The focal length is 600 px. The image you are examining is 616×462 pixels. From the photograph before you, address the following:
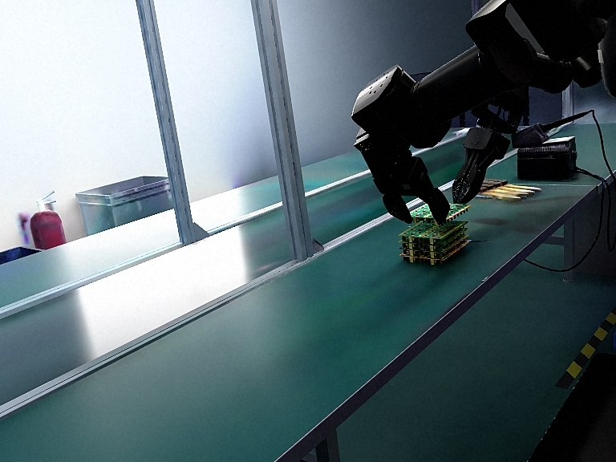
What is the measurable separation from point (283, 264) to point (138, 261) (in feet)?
1.224

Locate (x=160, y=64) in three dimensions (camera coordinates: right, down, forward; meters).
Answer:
(-0.348, -0.393, 1.418)

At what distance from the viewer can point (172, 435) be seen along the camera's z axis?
0.722m

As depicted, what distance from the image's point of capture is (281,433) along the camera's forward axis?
0.699 m

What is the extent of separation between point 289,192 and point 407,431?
1029mm

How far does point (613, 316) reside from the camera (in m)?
2.481

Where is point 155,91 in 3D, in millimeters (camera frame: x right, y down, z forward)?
(-364, -331, 1430)

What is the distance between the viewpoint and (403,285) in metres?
1.100

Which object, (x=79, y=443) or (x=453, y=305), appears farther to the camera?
(x=453, y=305)

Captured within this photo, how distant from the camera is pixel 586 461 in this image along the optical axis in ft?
4.085

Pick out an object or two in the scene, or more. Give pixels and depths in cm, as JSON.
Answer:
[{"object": "soldering station", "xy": [531, 160], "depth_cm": 176.3}, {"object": "circuit panel", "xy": [438, 233], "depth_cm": 119.0}, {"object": "soldering iron stand", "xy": [524, 139], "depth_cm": 177.6}]

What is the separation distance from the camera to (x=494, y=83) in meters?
0.783

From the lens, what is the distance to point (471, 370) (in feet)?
7.249

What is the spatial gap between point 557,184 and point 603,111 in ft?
4.117

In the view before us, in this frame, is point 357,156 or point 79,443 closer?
point 79,443

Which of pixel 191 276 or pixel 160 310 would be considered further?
pixel 191 276

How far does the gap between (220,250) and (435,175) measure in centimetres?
88.2

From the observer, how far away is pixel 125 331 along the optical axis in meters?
1.046
